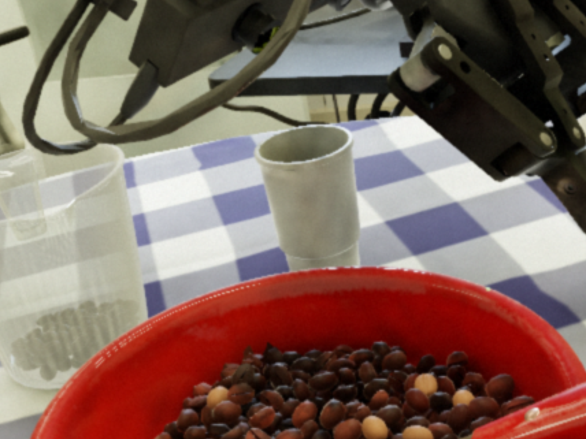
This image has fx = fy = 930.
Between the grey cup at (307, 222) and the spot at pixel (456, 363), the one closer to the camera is the spot at pixel (456, 363).
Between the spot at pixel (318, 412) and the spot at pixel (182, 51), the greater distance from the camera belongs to the spot at pixel (182, 51).
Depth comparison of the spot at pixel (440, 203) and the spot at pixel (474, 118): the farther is the spot at pixel (440, 203).
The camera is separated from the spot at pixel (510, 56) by 13.3in.
